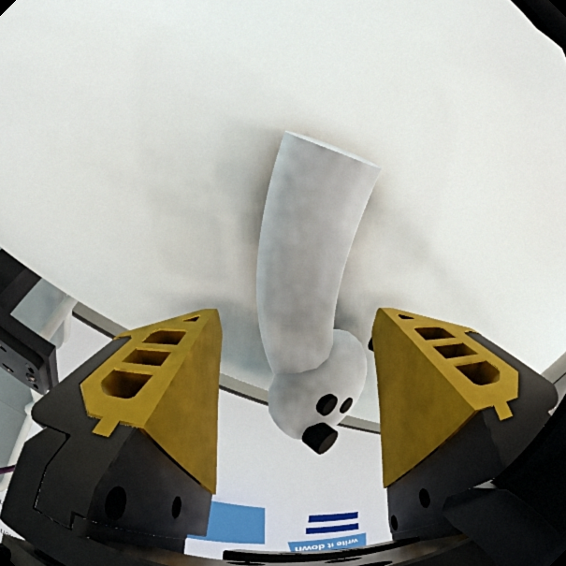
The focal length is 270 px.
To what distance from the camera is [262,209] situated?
3.66 inches

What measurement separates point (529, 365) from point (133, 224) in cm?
33.4

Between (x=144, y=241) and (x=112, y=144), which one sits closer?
(x=112, y=144)

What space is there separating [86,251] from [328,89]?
119 mm

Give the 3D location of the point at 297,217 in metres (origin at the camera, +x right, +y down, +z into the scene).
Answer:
(0.004, -0.016, 0.065)

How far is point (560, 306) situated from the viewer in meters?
0.131

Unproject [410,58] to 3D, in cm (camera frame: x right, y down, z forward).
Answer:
(4.2, -7.4, 5.9)

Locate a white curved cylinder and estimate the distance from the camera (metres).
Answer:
(304, 271), 0.073 metres

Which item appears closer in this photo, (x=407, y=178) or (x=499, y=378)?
(x=499, y=378)

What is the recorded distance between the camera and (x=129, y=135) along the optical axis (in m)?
0.073

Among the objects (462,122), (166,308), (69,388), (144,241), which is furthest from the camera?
(166,308)

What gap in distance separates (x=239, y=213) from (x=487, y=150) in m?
0.103

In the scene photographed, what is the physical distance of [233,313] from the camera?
4.81 inches

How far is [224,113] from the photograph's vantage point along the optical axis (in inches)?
2.86

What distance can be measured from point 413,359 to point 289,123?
0.259ft

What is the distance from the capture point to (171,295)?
11.5 centimetres

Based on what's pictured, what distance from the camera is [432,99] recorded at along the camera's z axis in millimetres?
67

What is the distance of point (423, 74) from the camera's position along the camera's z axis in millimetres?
62
